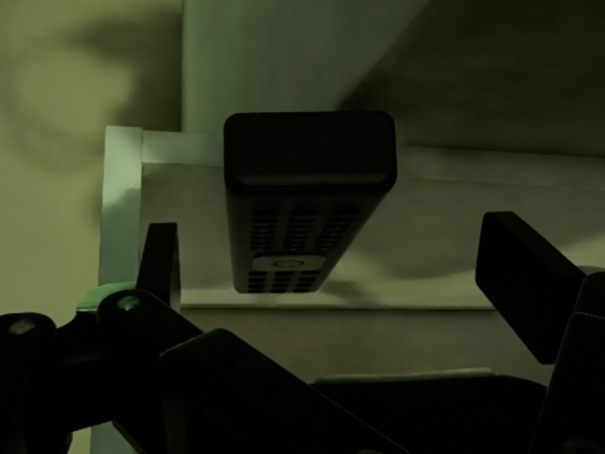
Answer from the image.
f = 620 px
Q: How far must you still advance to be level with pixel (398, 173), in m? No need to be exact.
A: Roughly 0.07 metres.
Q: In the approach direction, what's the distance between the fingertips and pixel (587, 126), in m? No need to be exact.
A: Roughly 0.06 metres ahead of the tips.
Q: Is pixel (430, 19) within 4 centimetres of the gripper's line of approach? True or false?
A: False
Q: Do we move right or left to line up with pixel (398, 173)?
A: Easy: right.
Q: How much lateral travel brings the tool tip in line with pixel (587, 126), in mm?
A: For pixel (587, 126): 107 millimetres right.
